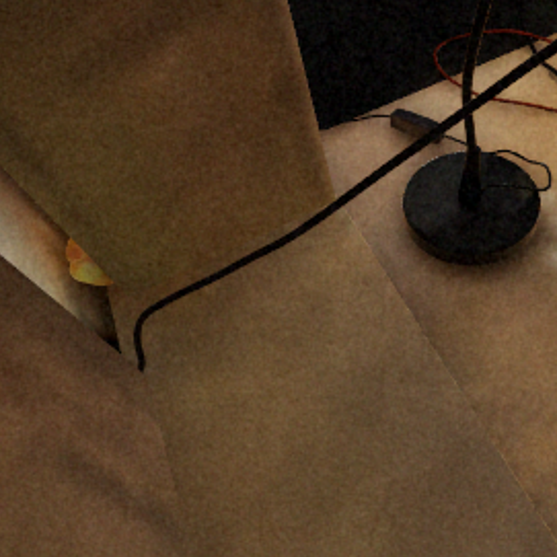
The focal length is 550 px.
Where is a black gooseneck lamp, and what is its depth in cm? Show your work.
Pixel: (494, 225)
Opposite edges: (427, 162), (517, 252)
Size in pixels = sqrt((517 - 427)**2 + (252 - 162)**2) = 127 px
True size ~ 12.0 cm
Distance = focal length * true size / size in pixels = 550 * 12.0 / 127 = 52.0 cm
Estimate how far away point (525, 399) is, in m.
0.42
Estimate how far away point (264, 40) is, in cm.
38.2
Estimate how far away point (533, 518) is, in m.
0.36
